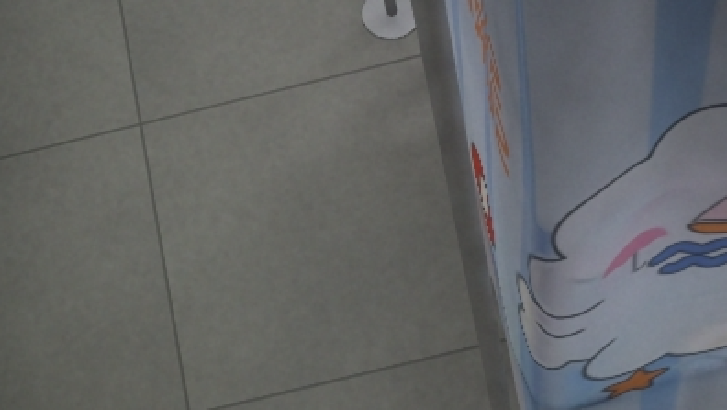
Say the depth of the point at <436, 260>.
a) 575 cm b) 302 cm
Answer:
b
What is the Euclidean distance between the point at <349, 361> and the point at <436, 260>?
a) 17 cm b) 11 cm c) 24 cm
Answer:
c
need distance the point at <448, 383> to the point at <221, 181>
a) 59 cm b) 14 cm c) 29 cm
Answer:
a
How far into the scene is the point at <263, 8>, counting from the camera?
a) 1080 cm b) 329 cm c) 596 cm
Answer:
b
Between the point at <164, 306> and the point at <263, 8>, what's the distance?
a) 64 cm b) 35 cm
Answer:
a
